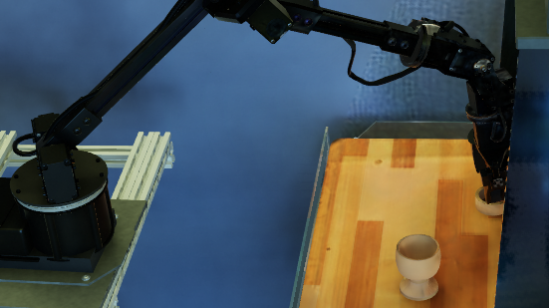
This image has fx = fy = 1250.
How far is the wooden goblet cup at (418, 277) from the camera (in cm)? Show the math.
True size ≈ 7.1 cm
Edges: (418, 234), (418, 301)
Size in pixels = 301 - 234 = 67 px
Distance from the camera = focal length * true size / size in pixels = 1250 * 7.1 / 67 = 132.5 cm
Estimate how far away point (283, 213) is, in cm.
176.6
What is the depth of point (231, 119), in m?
1.672
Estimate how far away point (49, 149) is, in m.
1.233
